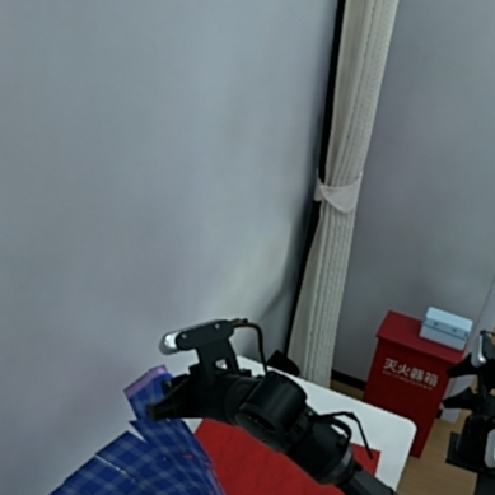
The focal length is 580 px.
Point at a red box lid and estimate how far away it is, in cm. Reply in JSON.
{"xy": [393, 332], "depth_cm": 233.8}
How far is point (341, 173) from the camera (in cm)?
196.2
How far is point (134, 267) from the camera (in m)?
1.14
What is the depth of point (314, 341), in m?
2.36
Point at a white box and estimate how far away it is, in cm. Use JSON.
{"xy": [437, 318], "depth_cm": 228.0}
